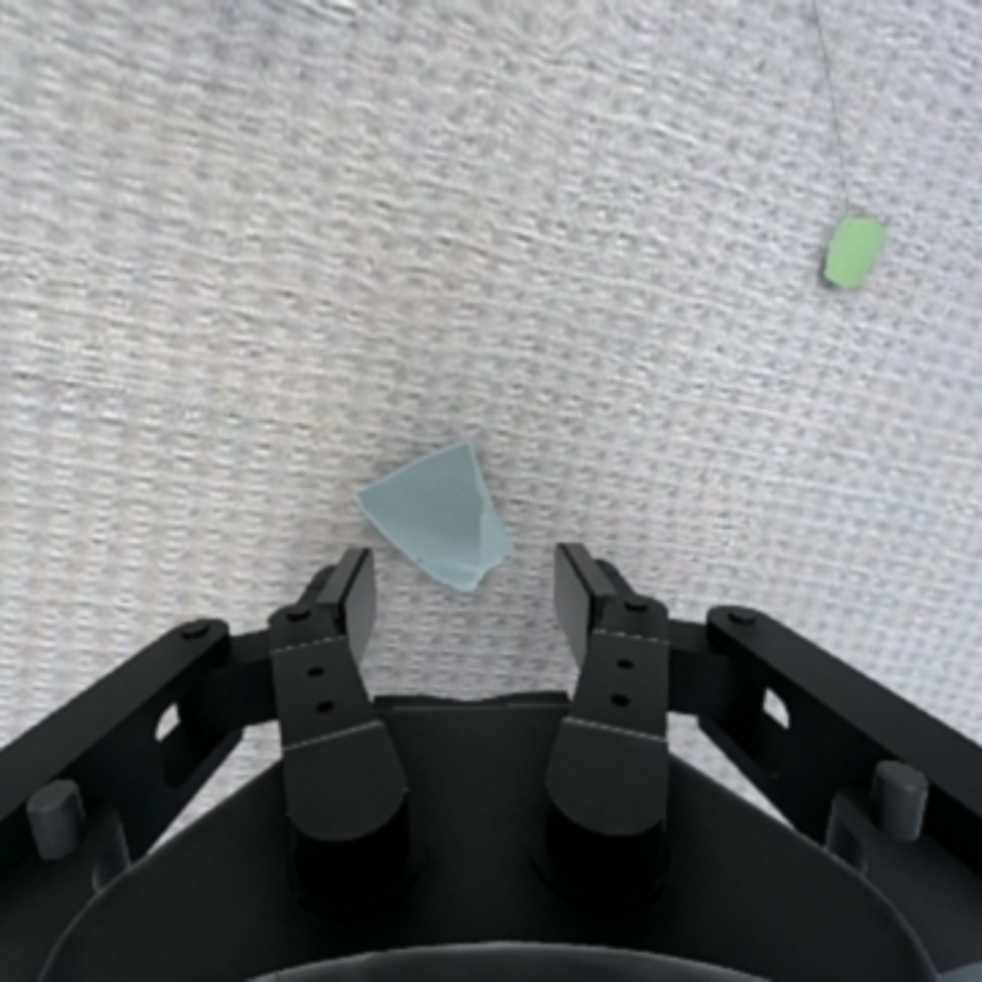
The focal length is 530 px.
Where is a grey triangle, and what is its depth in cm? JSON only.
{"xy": [448, 546], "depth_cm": 17.3}
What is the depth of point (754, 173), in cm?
18.6
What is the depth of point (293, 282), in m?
0.17
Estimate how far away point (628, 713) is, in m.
0.07
